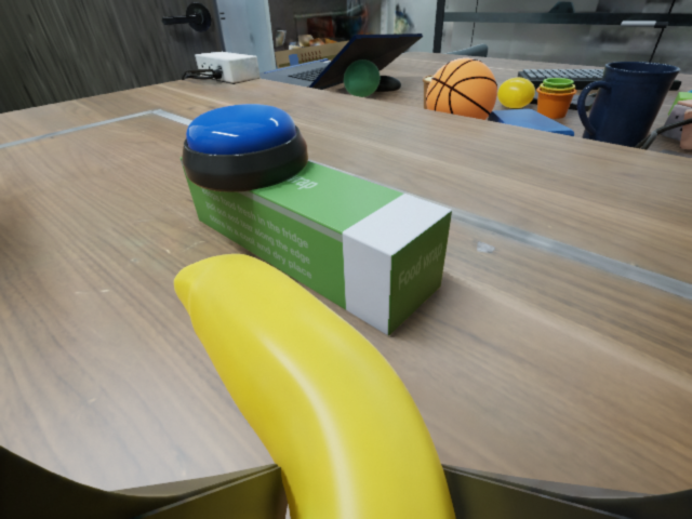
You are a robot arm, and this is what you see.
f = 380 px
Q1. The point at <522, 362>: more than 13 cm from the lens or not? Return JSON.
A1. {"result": true}

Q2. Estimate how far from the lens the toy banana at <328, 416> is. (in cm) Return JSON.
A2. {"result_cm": 8.0}

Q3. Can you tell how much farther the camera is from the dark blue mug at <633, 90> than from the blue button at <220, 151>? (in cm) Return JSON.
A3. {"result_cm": 26.1}

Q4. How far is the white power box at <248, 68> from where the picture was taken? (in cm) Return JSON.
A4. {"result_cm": 80.6}

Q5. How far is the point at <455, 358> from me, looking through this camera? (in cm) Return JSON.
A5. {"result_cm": 20.5}

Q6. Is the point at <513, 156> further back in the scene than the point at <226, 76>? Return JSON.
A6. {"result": false}

